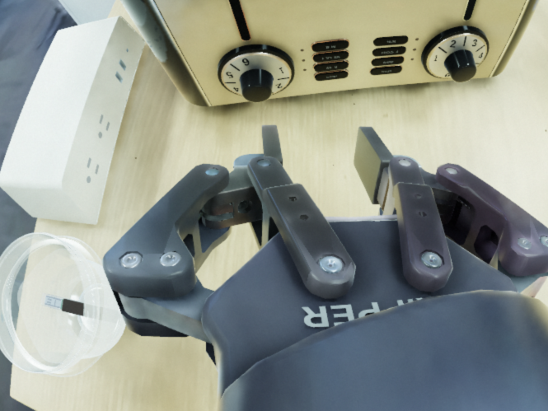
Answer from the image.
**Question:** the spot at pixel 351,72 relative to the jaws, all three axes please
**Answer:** right by 0.036 metres, up by 0.018 metres and forward by 0.079 metres

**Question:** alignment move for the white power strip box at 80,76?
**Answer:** left by 0.173 metres and up by 0.009 metres

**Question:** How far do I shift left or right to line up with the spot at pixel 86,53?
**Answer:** left by 0.174 metres

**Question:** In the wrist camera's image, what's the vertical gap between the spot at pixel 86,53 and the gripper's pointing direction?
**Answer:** up by 0.024 metres

